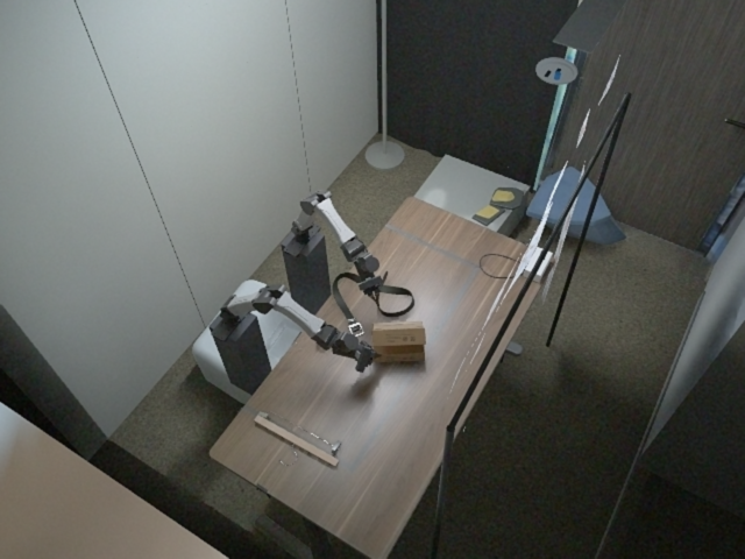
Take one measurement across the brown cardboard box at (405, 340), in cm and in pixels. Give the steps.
True size ≈ 19.9 cm
Endpoints: (372, 342), (425, 340)
Size in pixels = √((425 - 372)² + (342 - 340)²) = 53 px
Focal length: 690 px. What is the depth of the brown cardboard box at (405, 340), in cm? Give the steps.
Distance = focal length · true size / size in pixels = 690 · 19.9 / 53 = 259.1 cm
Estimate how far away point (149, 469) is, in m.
3.338
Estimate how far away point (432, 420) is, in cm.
254.0
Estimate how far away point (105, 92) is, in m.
2.497
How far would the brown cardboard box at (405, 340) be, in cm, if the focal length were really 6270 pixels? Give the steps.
Distance = focal length · true size / size in pixels = 6270 · 19.9 / 53 = 2354.2 cm
